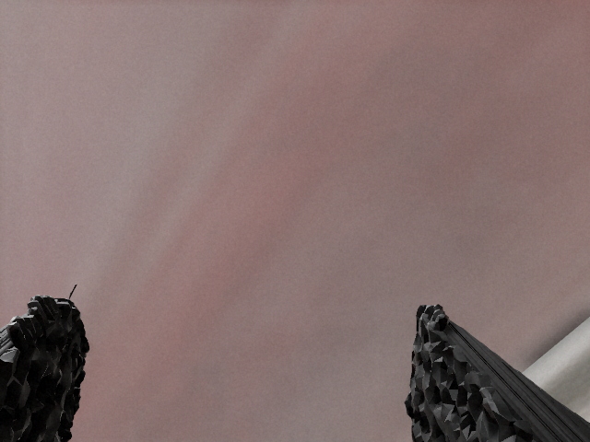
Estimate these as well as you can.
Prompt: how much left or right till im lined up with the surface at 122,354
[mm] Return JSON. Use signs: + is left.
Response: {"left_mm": 61}

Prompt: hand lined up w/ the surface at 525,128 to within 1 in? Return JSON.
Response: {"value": false}

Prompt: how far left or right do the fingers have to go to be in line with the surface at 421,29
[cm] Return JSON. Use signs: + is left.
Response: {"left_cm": -4.7}

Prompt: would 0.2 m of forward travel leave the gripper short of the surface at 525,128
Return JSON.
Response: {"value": false}

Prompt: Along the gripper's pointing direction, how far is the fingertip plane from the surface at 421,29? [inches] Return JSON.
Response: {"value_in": 3.8}

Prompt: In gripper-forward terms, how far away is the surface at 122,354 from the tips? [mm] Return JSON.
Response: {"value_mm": 100}

